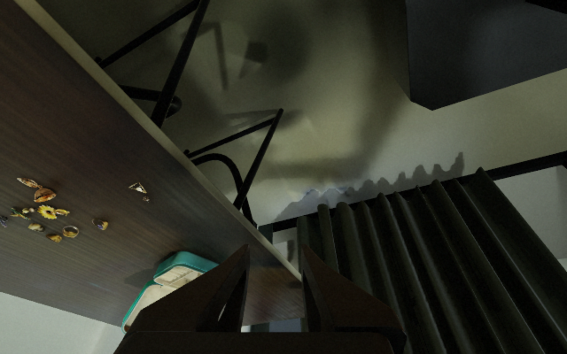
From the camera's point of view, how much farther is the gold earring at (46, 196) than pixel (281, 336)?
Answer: The depth of the gold earring at (46, 196) exceeds that of pixel (281, 336) by 252 mm.
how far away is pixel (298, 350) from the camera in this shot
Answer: Relative to the camera, pixel (298, 350) sits at a depth of 62 mm.
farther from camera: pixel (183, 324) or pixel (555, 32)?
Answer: Looking at pixel (183, 324) and pixel (555, 32), the one further back is pixel (555, 32).
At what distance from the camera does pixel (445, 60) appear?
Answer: Measured from the camera, pixel (445, 60) is 687 mm away.
